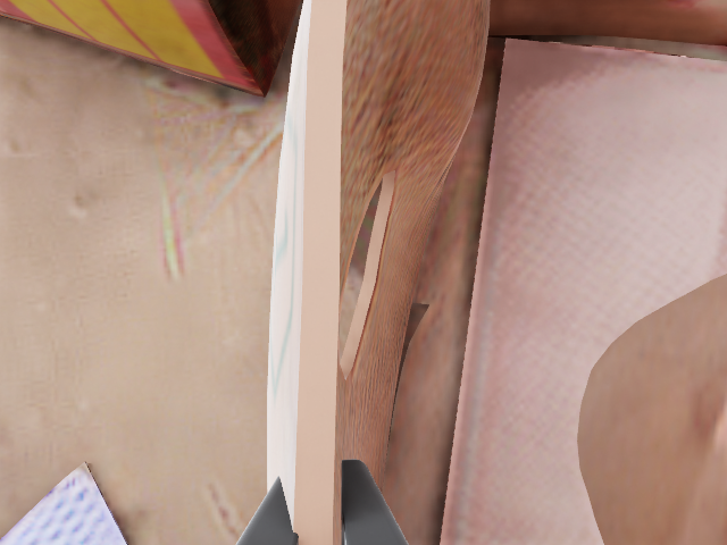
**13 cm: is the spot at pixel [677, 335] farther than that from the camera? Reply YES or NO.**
YES

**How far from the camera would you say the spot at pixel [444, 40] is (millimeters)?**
It's roughly 228 mm from the lens.

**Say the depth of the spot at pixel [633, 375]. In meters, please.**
Roughly 0.312 m from the viewpoint.

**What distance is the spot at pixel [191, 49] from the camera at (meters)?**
Somewhere near 0.339 m.

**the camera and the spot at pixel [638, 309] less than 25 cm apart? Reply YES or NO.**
NO

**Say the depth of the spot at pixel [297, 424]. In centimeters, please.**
Around 8.5 cm.

